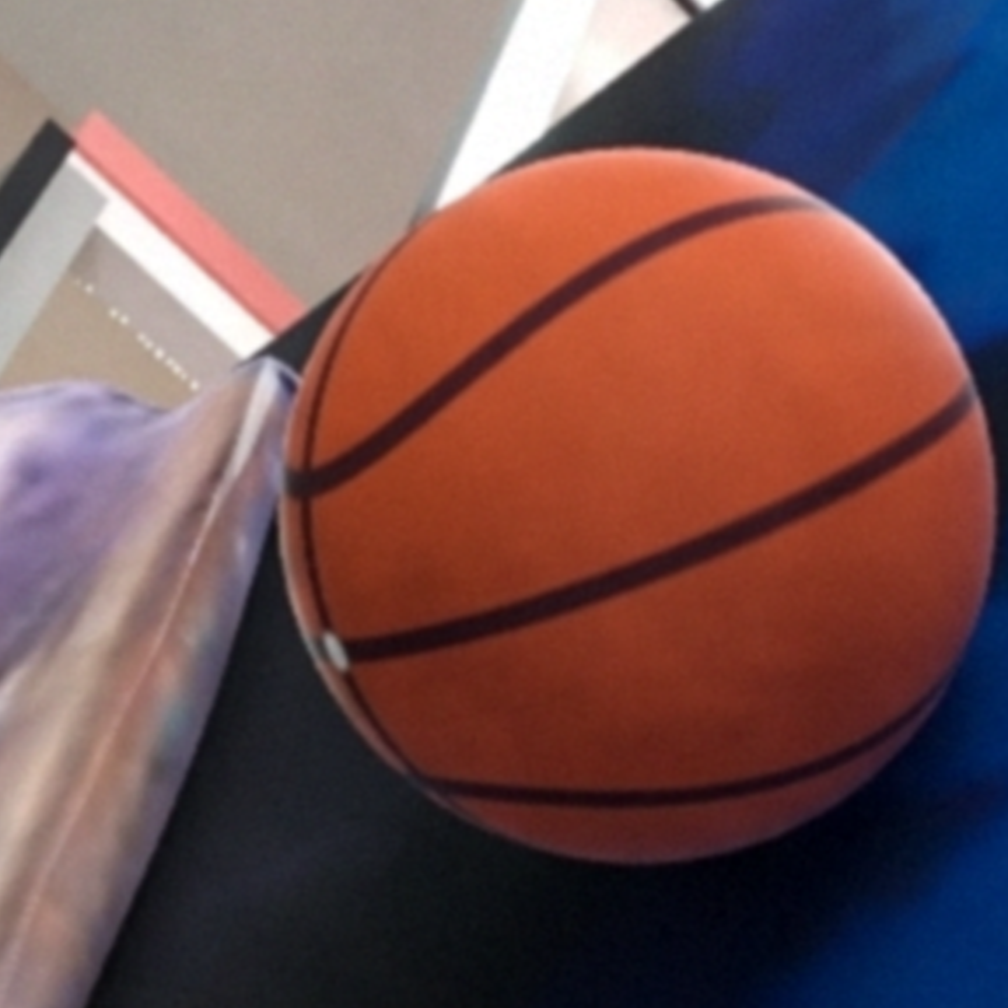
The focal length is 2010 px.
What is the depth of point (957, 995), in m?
0.152
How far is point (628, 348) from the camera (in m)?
0.147
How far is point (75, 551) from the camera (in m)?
0.341
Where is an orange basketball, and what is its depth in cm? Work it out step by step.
Pixel: (579, 579)
Opposite edges: (280, 507), (993, 507)
Span in the image = 993 - 280 = 713 px
True span ~ 5.6 cm
Depth = focal length * true span / span in the image = 2010 * 5.6 / 713 = 15.8 cm
